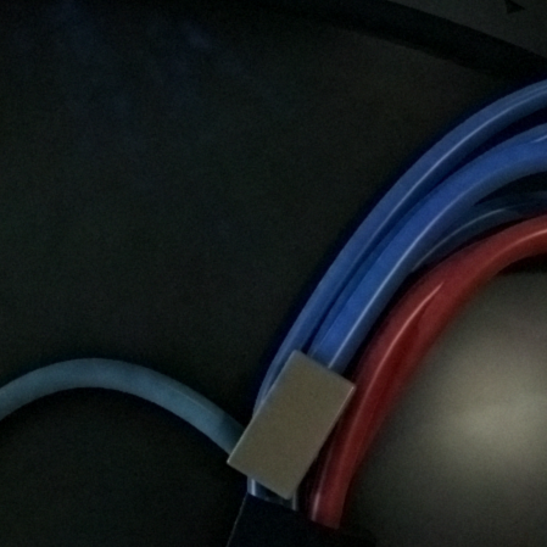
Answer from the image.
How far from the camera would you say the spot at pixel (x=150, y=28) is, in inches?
I'd estimate 5.3 in.

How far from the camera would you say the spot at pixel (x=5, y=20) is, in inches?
I'd estimate 5.4 in.

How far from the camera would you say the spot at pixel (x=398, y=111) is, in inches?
I'd estimate 5.1 in.

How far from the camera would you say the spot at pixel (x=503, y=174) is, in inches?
I'd estimate 3.8 in.

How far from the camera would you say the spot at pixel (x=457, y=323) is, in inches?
I'd estimate 4.6 in.

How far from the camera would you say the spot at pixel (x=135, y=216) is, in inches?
I'd estimate 4.8 in.

